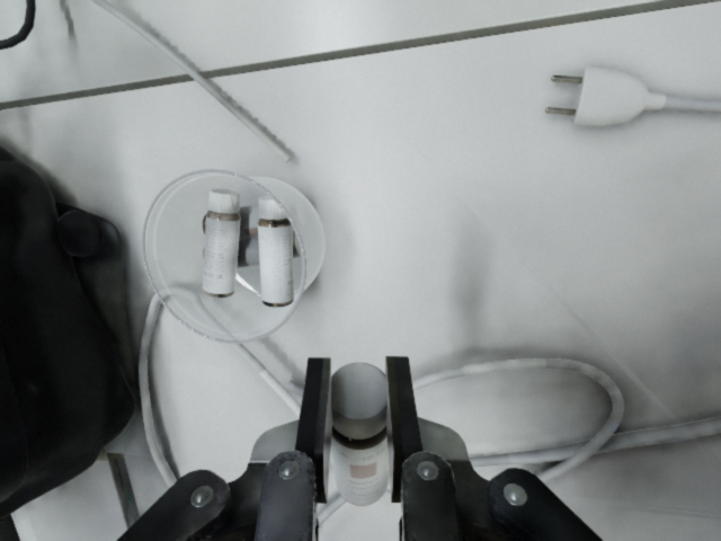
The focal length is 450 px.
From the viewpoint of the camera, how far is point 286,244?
0.313 metres

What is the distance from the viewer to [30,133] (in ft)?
1.239

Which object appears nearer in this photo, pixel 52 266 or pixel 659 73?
pixel 659 73

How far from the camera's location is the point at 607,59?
28.2 cm

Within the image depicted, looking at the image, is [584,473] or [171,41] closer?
[171,41]

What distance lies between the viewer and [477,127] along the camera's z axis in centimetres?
30.8

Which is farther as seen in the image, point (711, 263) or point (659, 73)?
point (711, 263)

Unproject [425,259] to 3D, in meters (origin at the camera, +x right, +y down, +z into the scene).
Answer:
(0.049, -0.008, 0.340)

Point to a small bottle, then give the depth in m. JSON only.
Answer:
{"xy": [276, 282], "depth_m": 0.317}

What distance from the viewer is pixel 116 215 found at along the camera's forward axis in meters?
0.383

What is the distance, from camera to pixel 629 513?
0.362 meters

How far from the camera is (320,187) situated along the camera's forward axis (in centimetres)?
34.1

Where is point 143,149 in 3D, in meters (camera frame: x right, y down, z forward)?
(-0.176, -0.098, 0.361)

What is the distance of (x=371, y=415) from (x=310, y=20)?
0.281m

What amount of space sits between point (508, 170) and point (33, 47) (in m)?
0.384

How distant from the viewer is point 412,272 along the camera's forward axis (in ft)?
1.129

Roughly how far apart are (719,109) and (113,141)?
0.431m

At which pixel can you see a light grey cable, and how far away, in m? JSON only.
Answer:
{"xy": [617, 92], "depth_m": 0.271}

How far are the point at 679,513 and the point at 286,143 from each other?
42.3 cm
